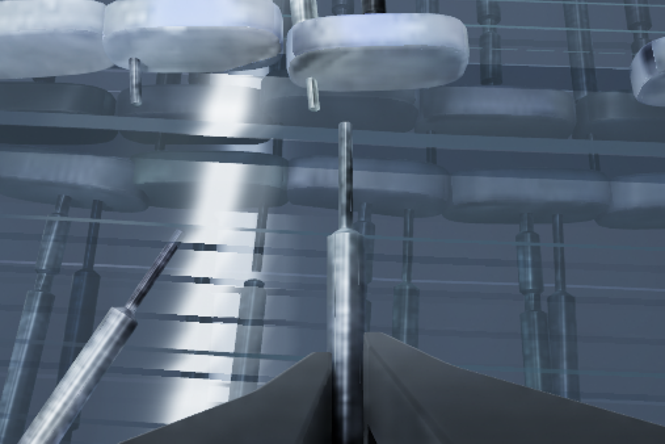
For the fingertips to meet the white rounded block near x=354, y=57, what sideways, vertical and forward/back shift is required? Round it. right by 0 centimeters, up by 4 centimeters and forward by 6 centimeters
